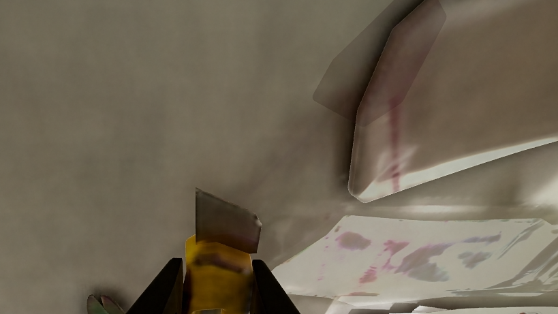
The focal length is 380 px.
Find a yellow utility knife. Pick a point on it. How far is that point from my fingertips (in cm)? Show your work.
Where the fingertips would meet: pixel (217, 274), depth ≈ 11.1 cm
Yellow utility knife: pixel (216, 283), depth ≈ 9.9 cm
Ahead = object depth − fingertip depth = 9.9 − 11.1 = -1.2 cm
Right of the fingertips ≈ 0.1 cm
Down from the fingertips ≈ -0.1 cm
Total distance = √(ahead² + right² + down²) = √((-1.2)² + 0.1² + (-0.1)²) = 1.2 cm
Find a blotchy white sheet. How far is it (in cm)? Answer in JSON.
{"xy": [385, 259], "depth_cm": 18.4}
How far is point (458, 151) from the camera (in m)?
0.14
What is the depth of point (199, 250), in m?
0.10
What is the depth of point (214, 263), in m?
0.09
